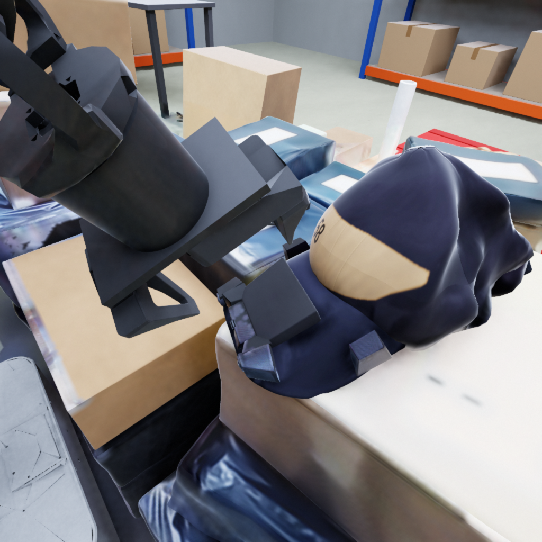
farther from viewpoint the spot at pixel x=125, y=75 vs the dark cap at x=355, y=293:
dark cap at x=355, y=293
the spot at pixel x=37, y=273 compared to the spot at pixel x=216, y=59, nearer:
spot at pixel x=37, y=273
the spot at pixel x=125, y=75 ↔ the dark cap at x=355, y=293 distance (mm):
225
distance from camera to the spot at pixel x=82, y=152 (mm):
104
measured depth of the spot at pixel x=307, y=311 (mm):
289
